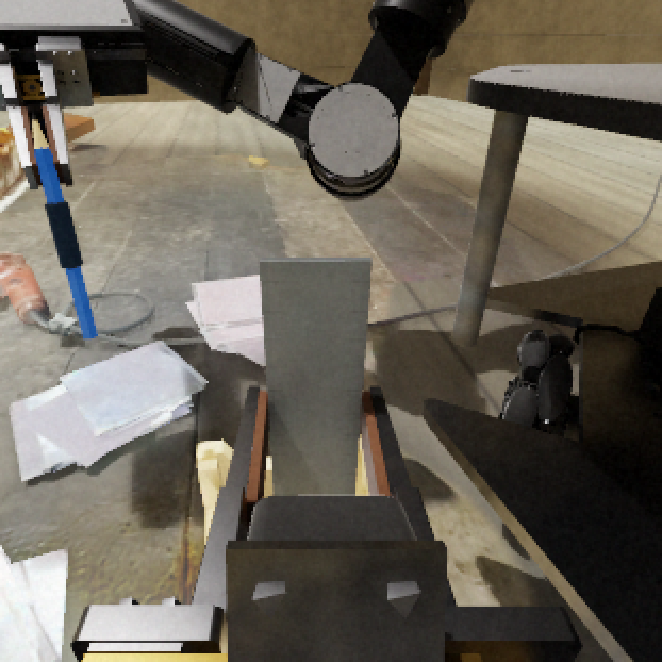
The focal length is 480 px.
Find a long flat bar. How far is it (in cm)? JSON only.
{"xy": [307, 396], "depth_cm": 16.0}
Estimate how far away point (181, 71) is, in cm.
38.5
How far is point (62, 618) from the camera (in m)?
0.33
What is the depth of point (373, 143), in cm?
38.9
